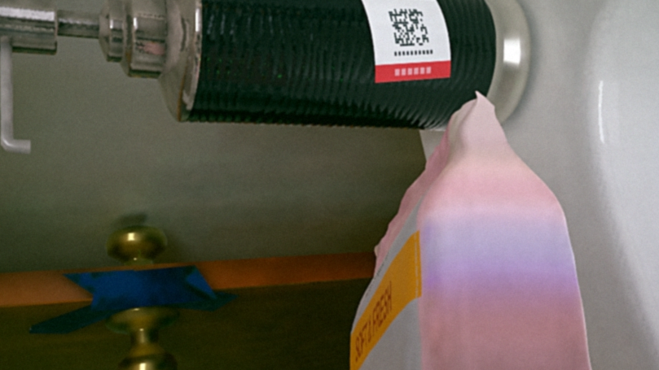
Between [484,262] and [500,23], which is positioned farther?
[500,23]

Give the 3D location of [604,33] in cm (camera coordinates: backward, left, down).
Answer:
(-24.6, -9.9, -5.5)

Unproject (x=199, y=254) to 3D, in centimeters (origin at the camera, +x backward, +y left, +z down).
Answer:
(-85.7, 16.0, 8.6)

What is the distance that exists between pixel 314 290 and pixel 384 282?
1.876 ft

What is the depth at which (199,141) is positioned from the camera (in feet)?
1.872

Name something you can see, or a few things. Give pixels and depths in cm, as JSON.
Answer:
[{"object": "pink wipes packet", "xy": [439, 293], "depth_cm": 13.5}]

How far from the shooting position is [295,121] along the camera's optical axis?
262mm

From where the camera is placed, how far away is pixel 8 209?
0.636m

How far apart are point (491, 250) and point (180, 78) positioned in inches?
5.33

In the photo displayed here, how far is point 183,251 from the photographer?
0.837 meters

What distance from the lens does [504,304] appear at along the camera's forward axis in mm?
135

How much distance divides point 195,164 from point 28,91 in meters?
0.175

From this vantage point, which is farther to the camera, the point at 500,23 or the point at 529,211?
the point at 500,23

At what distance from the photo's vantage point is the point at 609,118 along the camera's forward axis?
250 millimetres

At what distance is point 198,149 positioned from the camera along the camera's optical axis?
1.918ft

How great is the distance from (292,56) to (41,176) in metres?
0.415

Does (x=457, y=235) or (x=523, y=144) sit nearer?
(x=457, y=235)

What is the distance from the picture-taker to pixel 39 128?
1.677 ft
